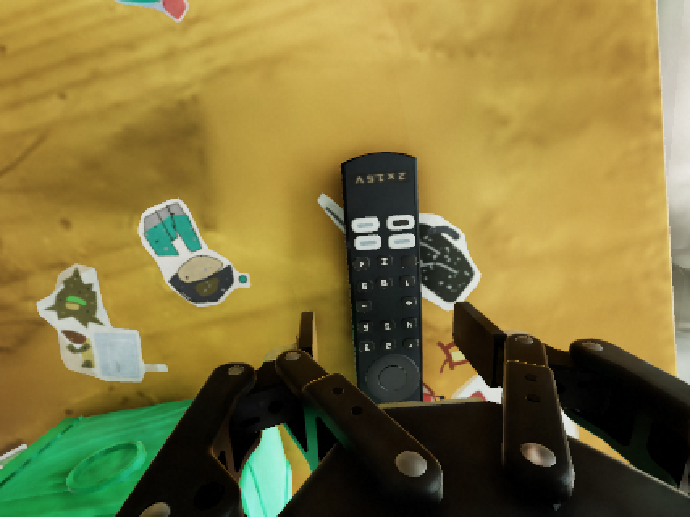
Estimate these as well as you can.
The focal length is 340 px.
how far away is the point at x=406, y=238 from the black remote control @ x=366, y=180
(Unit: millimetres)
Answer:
approximately 34mm
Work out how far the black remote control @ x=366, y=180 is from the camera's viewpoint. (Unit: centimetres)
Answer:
approximately 15.9cm
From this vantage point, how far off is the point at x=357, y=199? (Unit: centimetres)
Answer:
approximately 16.1cm
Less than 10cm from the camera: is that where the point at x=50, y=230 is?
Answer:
nope
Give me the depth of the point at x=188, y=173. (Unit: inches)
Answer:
approximately 6.6in
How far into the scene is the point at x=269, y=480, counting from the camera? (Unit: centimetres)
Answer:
approximately 16.2cm
